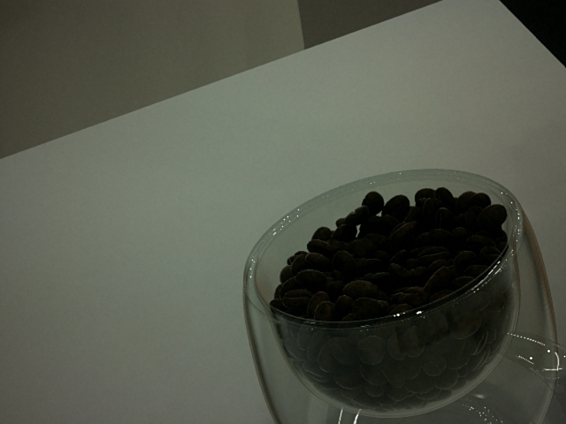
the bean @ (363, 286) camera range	60.0cm
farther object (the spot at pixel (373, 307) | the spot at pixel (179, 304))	The spot at pixel (179, 304)
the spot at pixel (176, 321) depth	74.8cm
